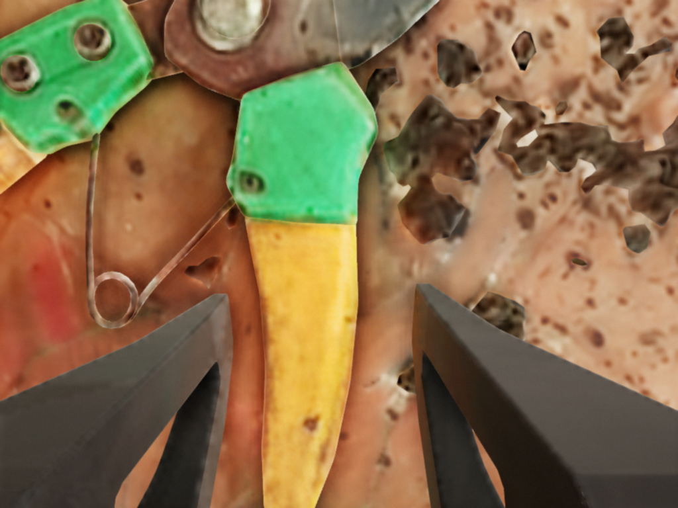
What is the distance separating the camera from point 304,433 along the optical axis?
12.3 cm

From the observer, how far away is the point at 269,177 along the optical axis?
4.62 inches

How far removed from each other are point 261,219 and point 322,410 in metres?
0.039

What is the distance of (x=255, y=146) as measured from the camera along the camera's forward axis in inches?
4.59

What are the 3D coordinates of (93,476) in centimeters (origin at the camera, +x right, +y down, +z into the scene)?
(-2.5, 2.2, 6.3)

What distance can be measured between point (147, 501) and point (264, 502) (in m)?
0.033

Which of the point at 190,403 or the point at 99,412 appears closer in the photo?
the point at 99,412

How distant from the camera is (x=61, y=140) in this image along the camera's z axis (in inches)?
4.77

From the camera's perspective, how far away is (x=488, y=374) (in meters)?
0.071

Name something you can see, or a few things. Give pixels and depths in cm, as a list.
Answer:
- pruning shears (65, 101): 11.8 cm

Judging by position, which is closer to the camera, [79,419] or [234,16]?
[79,419]

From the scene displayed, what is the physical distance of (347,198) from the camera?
118 mm

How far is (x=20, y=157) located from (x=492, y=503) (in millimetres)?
106

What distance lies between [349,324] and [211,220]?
35 mm

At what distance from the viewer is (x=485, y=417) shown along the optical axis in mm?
72

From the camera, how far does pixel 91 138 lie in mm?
127

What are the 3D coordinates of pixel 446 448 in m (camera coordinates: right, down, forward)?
(0.018, 0.032, 0.104)

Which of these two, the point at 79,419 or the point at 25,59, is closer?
the point at 79,419
